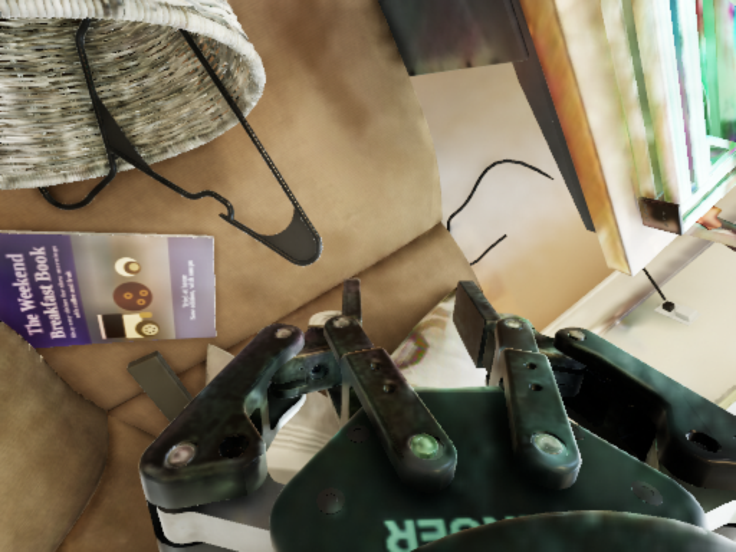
Between the black plastic hanger located at (x=302, y=233) and pixel (x=608, y=496), the one closer to the camera is pixel (x=608, y=496).
Between the grey wicker basket located at (x=191, y=104) and pixel (x=453, y=276), the one closer to the camera is the grey wicker basket located at (x=191, y=104).
Between the dark grey block located at (x=160, y=385) and pixel (x=150, y=212), the one closer to the camera is pixel (x=150, y=212).
